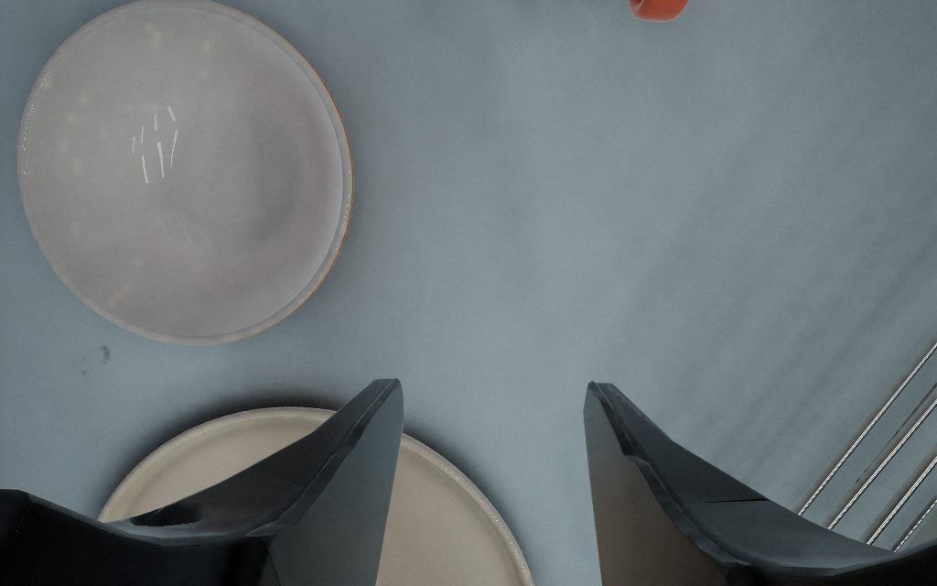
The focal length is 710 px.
does the silver wire dish rack at [853, 445] fall within 0.4 metres of gripper tips
Format: JSON Answer: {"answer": true}
Distance from the jaw tips to the point at [66, 180] along the approach axis in m? Format: JSON Answer: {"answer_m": 0.117}
Is the point at [290, 57] on the gripper's line, within 0.05 metres? Format: JSON Answer: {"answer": false}
the point at [187, 21] less than 0.4 metres from the end effector fingertips
Format: JSON Answer: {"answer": true}
For alignment with the point at [66, 180], is a left correction of the hand required? Format: JSON Answer: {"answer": true}
Along the approach axis, how far is the point at [290, 57] ahead of the jaws in m? Format: JSON Answer: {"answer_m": 0.131}
